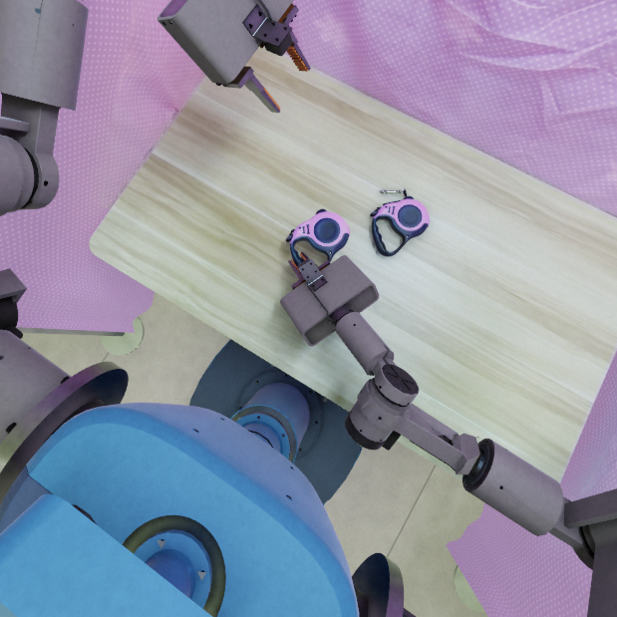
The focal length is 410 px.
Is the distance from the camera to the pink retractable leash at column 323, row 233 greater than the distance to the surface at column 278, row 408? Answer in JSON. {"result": false}
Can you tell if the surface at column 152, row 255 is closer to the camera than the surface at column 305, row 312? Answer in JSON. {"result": false}
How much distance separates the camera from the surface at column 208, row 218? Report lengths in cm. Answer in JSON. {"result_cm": 84.3}
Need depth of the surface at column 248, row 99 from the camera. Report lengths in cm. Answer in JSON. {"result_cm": 86.1}
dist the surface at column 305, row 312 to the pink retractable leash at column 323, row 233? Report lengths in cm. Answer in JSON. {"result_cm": 17.0}
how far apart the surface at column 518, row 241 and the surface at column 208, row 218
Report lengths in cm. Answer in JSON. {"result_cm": 63.6}
